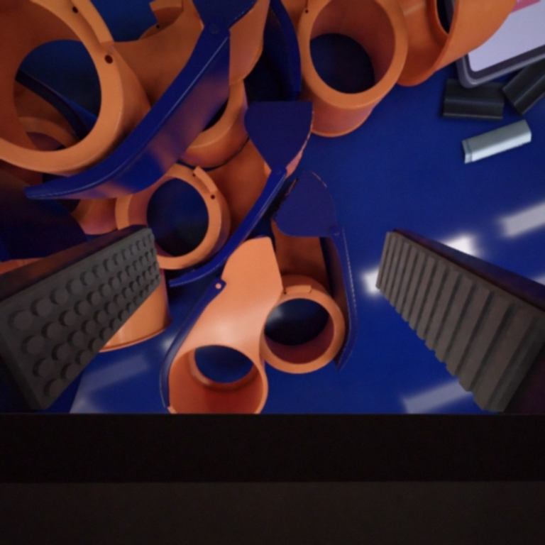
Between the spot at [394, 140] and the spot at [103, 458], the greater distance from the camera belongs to the spot at [394, 140].
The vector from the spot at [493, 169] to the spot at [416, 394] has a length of 23.9 centimetres.
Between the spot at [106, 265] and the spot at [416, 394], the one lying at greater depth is the spot at [416, 394].
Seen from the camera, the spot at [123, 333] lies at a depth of 16.5 centimetres.
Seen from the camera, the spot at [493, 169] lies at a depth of 22.6 centimetres.
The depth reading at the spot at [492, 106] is 21.2 centimetres.
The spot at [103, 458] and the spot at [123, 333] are 17.3 centimetres apart.
